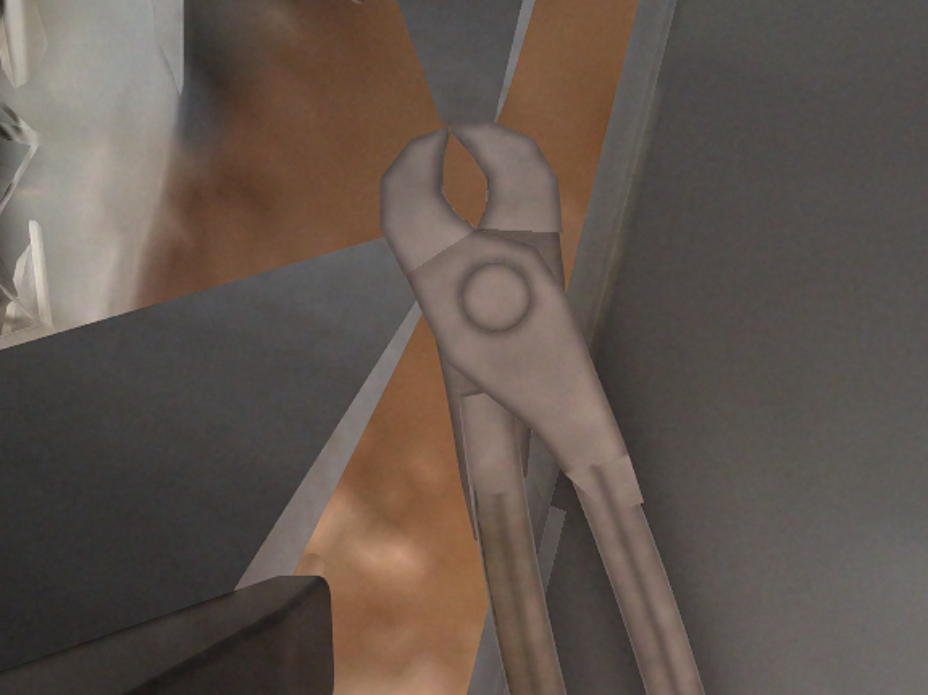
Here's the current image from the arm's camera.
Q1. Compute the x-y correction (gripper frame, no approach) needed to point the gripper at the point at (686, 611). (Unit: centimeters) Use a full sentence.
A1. It's 0.9 cm to the right and 4.3 cm down in the gripper's frame.

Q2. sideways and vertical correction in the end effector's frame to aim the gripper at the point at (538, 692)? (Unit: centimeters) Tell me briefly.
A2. Go 1.6 cm to the left and 4.9 cm down.

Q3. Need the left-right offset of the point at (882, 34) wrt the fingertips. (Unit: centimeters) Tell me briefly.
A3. Should be 4.1 cm to the right.

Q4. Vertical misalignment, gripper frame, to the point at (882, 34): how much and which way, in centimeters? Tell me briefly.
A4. Approximately 5.6 cm up.

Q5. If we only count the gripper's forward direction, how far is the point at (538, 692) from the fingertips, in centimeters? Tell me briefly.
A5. Still 9.1 cm.

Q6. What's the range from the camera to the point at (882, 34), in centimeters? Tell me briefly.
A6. It's roughly 21.0 cm from the lens.

